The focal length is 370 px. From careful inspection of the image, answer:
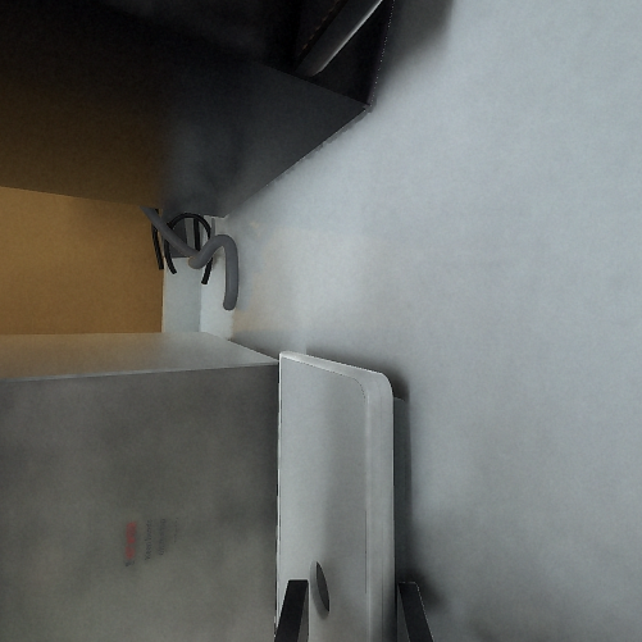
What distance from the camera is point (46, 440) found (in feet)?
0.577

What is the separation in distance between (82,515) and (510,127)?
0.237 metres

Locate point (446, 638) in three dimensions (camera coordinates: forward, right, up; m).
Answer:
(0.133, 0.044, -0.110)

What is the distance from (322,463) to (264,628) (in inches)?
5.71

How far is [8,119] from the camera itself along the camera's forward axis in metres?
0.203

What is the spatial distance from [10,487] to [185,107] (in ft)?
0.611

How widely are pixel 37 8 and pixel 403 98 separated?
131mm

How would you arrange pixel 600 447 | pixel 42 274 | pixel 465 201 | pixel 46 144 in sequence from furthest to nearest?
pixel 42 274 > pixel 46 144 > pixel 465 201 > pixel 600 447

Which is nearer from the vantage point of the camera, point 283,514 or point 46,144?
point 283,514

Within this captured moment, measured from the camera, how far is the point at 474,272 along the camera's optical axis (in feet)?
0.388

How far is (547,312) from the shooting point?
97 mm

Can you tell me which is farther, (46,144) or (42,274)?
(42,274)

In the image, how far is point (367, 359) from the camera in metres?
0.175

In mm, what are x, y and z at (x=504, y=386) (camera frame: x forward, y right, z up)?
(110, 56, -19)

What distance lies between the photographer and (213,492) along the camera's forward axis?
0.212 metres

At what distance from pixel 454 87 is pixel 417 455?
0.452 feet

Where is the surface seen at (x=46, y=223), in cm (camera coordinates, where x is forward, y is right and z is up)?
(47.9, -34.0, 12.5)

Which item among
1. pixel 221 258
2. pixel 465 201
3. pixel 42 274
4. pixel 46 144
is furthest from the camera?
pixel 42 274

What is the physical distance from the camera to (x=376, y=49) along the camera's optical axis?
0.504 ft

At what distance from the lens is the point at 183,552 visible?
0.680 feet

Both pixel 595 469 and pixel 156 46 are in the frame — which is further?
pixel 156 46

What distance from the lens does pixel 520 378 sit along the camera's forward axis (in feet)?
0.344

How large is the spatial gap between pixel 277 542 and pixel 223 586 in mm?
39
